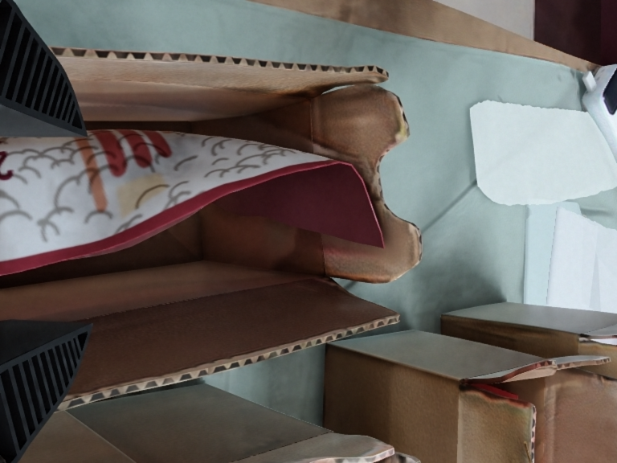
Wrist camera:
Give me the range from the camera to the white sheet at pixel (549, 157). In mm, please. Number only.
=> 730
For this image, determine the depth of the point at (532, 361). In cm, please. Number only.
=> 49.2
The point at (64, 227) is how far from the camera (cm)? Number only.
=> 29.8
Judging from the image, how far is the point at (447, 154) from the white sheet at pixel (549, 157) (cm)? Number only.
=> 15.9
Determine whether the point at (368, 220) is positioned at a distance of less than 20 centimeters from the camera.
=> No.
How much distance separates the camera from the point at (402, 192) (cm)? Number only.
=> 60.1
